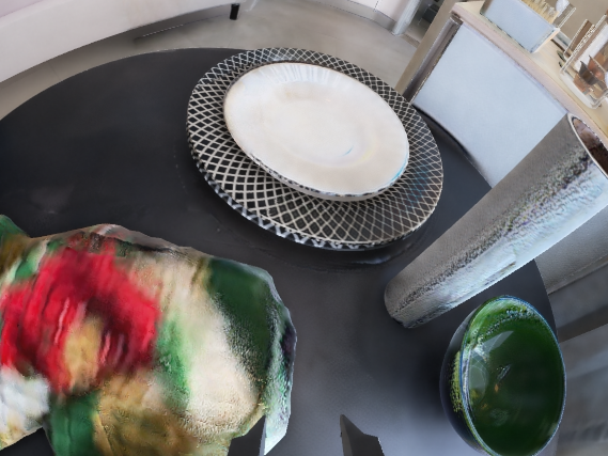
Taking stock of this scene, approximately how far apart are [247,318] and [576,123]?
0.796ft

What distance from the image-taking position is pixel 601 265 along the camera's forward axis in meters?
0.36

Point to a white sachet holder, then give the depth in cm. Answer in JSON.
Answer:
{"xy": [501, 14], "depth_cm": 30.4}

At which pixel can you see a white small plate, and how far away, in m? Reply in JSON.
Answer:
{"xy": [314, 111], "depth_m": 0.349}

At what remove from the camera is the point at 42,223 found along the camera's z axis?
0.23 meters

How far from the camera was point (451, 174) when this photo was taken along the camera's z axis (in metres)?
0.40

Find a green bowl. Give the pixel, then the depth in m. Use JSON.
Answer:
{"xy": [511, 417], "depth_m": 0.231}

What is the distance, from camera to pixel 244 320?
0.779ft

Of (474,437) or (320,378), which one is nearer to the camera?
(474,437)

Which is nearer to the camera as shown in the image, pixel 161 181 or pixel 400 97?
pixel 161 181

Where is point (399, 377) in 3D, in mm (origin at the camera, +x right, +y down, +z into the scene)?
(78, 121, 252)

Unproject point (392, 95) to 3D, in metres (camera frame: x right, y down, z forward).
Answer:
(0.112, -0.166, 0.399)

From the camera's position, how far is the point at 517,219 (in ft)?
0.51

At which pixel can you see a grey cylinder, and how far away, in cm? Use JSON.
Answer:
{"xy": [554, 206], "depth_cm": 13.5}

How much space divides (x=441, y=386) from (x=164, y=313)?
0.21 meters

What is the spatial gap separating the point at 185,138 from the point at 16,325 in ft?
0.74

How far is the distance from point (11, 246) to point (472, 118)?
1.693ft

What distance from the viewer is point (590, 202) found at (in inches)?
4.76

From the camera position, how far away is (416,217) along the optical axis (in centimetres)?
30.2

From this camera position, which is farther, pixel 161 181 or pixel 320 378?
pixel 161 181

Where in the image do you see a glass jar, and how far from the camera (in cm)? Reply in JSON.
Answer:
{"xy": [604, 53], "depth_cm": 24.6}

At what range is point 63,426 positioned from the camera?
0.522 ft
